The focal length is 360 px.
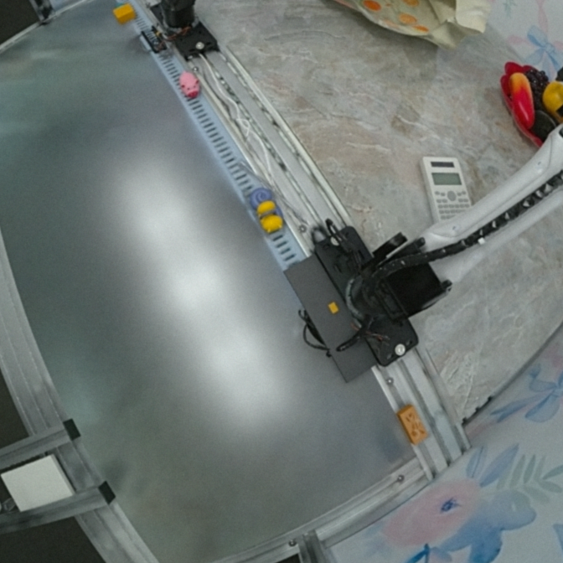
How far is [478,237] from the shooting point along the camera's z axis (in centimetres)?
29.5

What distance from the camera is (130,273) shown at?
1.560 ft

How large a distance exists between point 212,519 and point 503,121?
888 millimetres

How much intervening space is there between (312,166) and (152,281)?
297mm

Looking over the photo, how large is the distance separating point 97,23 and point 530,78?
0.96 meters

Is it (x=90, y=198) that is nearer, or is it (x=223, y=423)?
(x=223, y=423)

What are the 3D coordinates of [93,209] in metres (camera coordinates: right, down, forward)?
(-0.288, -0.109, 0.484)

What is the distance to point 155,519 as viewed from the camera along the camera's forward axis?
1.380 ft

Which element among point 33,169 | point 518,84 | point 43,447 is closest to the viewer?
point 43,447

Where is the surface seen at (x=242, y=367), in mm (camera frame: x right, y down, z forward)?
(-51, 117, 471)

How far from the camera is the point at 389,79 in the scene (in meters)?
0.58

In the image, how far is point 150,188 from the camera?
498 millimetres

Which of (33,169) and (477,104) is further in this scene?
(477,104)

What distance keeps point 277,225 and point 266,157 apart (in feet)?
0.37

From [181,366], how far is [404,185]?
438mm

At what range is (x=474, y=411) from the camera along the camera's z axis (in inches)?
20.03

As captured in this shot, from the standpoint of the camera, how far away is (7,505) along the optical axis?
300 mm

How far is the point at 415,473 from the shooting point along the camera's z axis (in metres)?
0.48

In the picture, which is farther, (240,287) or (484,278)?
(484,278)

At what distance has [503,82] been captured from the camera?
0.57 m

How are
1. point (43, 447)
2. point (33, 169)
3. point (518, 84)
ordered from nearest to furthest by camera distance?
1. point (43, 447)
2. point (33, 169)
3. point (518, 84)

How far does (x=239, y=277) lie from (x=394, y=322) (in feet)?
0.71

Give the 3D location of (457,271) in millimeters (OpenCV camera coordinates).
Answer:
(178, -8, 330)
